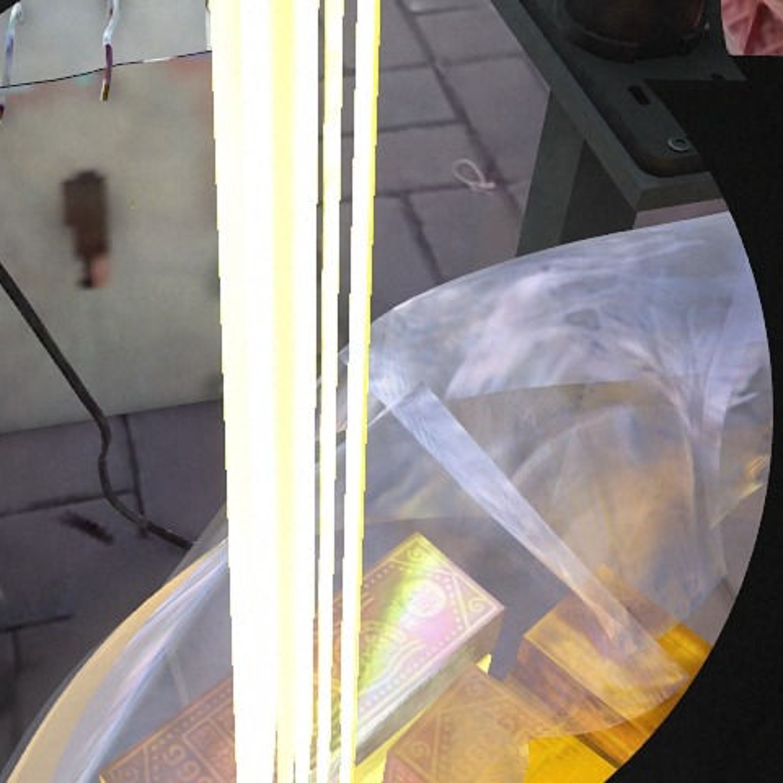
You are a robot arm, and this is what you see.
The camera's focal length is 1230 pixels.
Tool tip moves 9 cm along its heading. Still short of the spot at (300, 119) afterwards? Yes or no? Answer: no
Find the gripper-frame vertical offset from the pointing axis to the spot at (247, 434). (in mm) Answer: Go 12 mm down.
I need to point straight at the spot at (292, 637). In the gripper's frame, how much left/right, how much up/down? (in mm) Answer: It's 2 mm left and 51 mm down.
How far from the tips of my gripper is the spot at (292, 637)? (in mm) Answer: That's about 95 mm.
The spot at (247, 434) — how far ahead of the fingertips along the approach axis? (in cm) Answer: 7.6 cm forward.
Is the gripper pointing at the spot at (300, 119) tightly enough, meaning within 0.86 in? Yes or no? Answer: no
